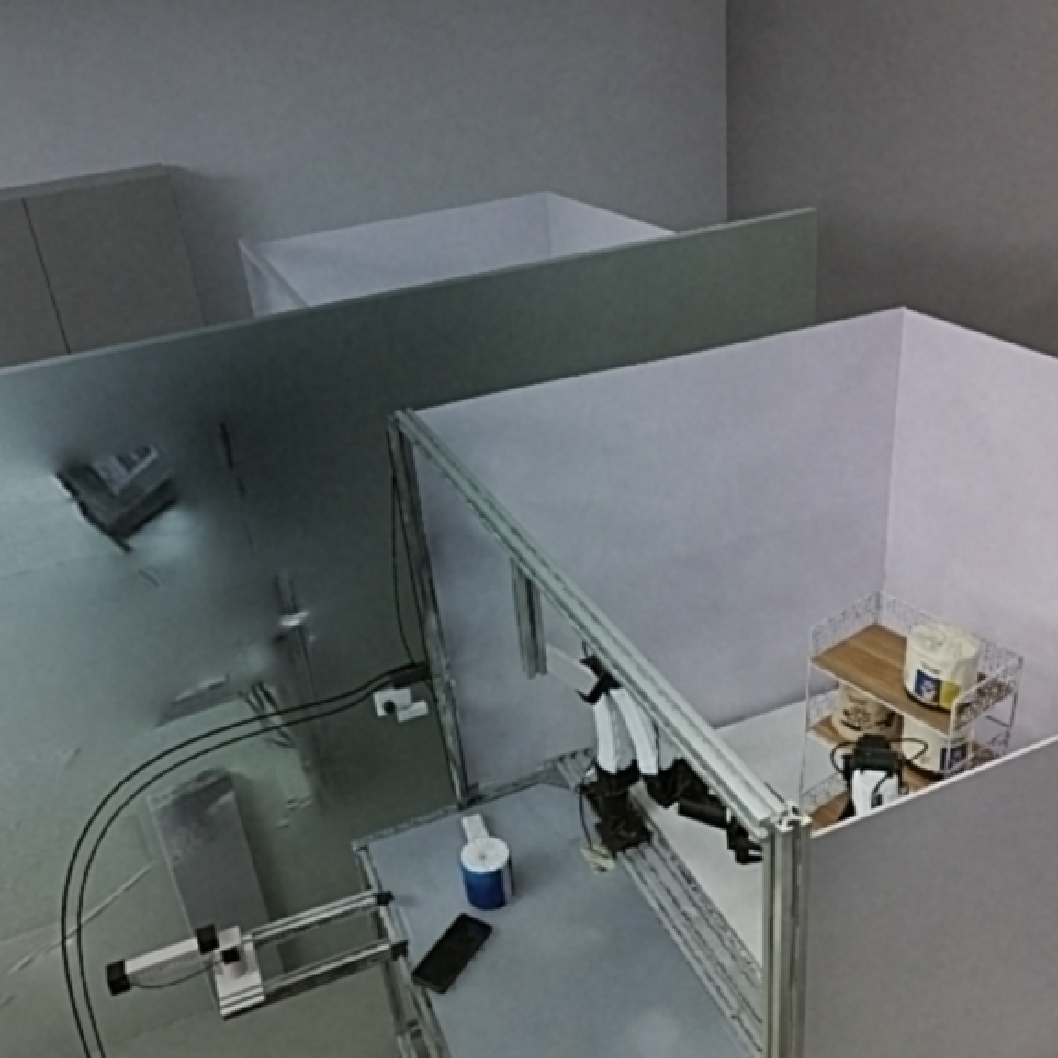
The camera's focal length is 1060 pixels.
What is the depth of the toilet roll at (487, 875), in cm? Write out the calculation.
True span ≈ 14.4 cm
Edges: (481, 835), (493, 911)
Apparent span = √((493 - 481)² + (911 - 835)²) = 77 px
Depth = focal length × true span / apparent span = 1060 × 14.4 / 77 = 198.2 cm
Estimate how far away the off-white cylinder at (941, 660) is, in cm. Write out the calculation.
True span ≈ 15.6 cm
Edges: (933, 710), (948, 622)
Apparent span = √((948 - 933)² + (710 - 622)²) = 89 px
Depth = focal length × true span / apparent span = 1060 × 15.6 / 89 = 185.8 cm
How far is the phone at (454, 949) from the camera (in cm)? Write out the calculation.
True span ≈ 16.9 cm
Edges: (425, 986), (479, 920)
Apparent span = √((479 - 425)² + (986 - 920)²) = 85 px
Depth = focal length × true span / apparent span = 1060 × 16.9 / 85 = 210.8 cm
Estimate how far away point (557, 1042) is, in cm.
181.8
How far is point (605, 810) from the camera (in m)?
2.228
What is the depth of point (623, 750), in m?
2.140
